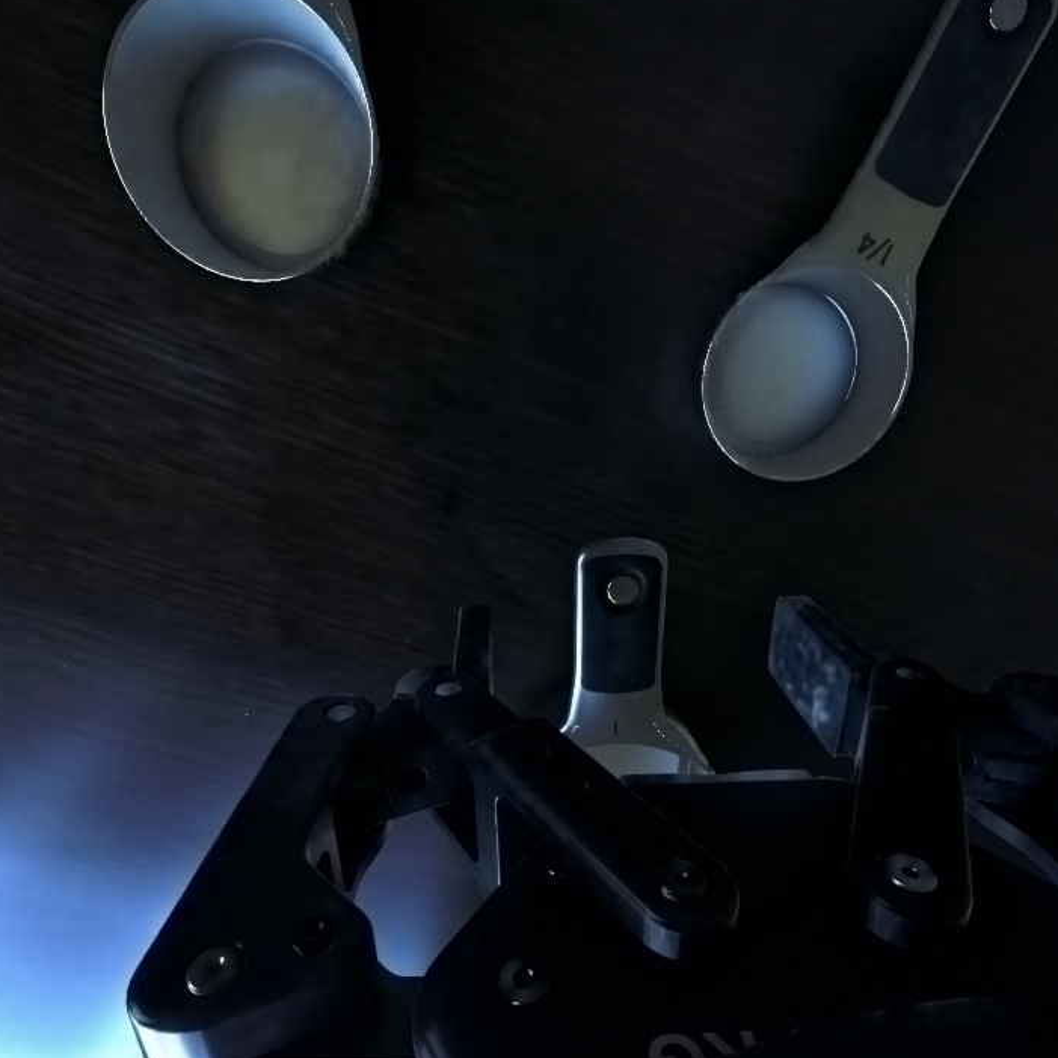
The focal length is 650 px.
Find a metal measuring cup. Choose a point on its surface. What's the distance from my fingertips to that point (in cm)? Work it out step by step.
Where the fingertips would meet: pixel (629, 623), depth ≈ 17.2 cm
Metal measuring cup: pixel (289, 184), depth ≈ 18.5 cm
Ahead = object depth - fingertip depth = 18.5 - 17.2 = 1.3 cm
Right of the fingertips ≈ -9.3 cm
Down from the fingertips ≈ -12.3 cm
Total distance = sqrt(ahead^2 + right^2 + down^2) = sqrt(1.3^2 + (-9.3)^2 + (-12.3)^2) = 15.5 cm
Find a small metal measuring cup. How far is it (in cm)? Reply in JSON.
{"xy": [802, 372], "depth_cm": 20.7}
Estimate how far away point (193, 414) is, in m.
0.208
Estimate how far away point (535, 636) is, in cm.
23.9
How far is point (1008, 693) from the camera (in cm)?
11.3
